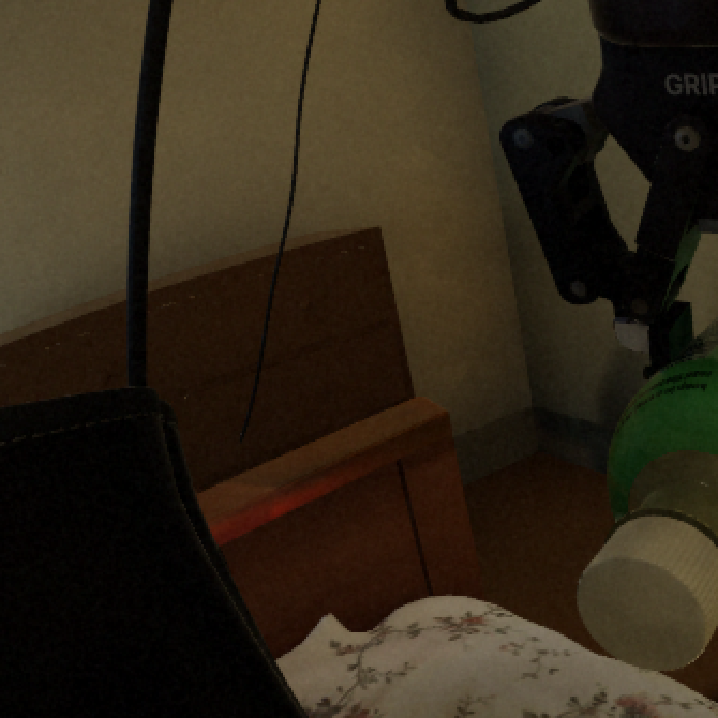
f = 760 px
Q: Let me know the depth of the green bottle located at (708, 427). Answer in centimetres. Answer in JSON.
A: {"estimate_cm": 15.8}
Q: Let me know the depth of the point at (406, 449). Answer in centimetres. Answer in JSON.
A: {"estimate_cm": 59.9}
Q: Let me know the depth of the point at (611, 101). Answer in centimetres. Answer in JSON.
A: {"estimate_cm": 18.3}
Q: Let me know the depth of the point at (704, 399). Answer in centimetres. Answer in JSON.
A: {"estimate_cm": 16.2}
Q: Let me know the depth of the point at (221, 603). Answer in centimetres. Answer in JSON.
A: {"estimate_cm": 21.3}
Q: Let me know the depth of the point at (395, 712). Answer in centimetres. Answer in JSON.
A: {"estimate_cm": 44.8}
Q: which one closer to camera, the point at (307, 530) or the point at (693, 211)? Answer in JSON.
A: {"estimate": "point at (693, 211)"}
